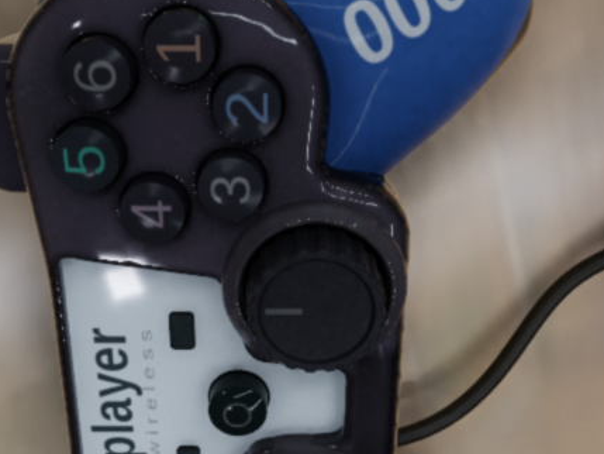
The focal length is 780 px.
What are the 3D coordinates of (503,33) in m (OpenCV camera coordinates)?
(0.032, -0.031, 0.125)

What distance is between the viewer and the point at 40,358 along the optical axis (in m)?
0.169

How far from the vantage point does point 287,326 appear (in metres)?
0.113

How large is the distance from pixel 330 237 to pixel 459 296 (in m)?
0.070

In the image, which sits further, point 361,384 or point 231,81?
point 361,384

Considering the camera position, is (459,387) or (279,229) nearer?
(279,229)

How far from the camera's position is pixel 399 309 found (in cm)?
11.9

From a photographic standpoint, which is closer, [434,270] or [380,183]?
[380,183]

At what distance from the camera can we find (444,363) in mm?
180

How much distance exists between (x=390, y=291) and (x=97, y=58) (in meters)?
0.053

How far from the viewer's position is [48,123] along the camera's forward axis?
0.109m

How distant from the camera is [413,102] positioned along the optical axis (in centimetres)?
11.6

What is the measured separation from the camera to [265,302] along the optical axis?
111mm

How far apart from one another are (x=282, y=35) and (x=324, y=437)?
0.067 m

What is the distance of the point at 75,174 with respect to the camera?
10.9 centimetres

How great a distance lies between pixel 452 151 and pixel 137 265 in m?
0.075

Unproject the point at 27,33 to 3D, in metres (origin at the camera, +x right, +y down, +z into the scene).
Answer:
(-0.038, -0.026, 0.106)

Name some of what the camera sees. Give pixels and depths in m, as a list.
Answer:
- black cable (599, 258): 0.167 m
